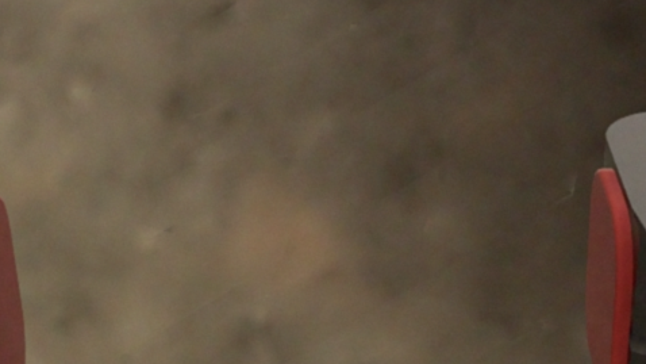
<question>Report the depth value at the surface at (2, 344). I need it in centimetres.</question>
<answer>The surface at (2, 344) sits about 19.1cm away.</answer>
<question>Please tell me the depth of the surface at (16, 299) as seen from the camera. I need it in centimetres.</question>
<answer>Its depth is about 20.9cm.</answer>
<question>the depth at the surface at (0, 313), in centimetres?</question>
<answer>Depth: 19.2cm.</answer>
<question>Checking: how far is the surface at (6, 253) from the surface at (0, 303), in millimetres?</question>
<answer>Around 12mm.</answer>
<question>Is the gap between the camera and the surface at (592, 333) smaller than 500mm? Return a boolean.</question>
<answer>True</answer>
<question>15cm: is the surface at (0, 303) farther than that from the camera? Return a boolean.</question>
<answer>True</answer>
